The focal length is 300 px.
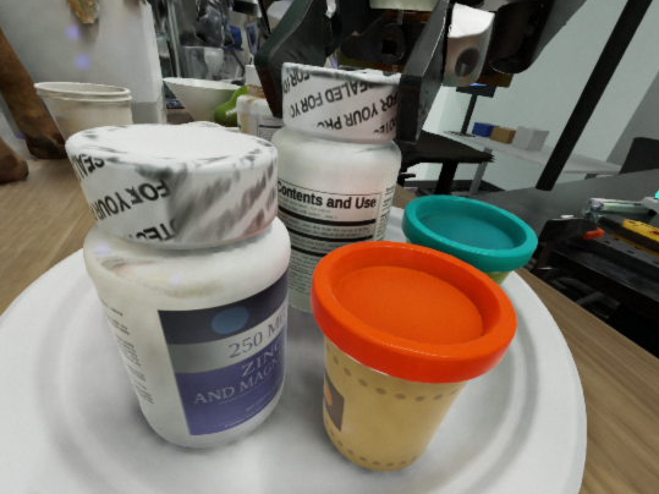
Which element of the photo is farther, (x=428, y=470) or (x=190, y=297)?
(x=428, y=470)

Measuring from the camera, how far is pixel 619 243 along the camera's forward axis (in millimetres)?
364

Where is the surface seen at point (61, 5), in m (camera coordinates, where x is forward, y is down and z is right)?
(0.303, -0.208, -0.235)

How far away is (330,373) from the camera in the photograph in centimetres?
7.8

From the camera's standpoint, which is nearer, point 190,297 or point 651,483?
point 190,297

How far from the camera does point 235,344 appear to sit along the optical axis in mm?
70

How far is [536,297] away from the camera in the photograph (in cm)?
13.8

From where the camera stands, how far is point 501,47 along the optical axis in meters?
0.11

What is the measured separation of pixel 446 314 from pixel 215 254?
0.06 m

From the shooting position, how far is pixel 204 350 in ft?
0.22

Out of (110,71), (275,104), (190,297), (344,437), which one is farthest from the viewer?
(110,71)

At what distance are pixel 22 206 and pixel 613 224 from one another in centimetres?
61.0

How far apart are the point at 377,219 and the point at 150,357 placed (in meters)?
0.08

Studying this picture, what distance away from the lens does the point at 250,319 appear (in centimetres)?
7.0

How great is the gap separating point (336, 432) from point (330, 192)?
7.3 centimetres

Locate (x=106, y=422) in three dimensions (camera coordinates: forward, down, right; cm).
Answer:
(8.5, 5.2, -6.5)

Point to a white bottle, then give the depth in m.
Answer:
(219, 335), 0.067 m

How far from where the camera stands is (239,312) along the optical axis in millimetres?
67
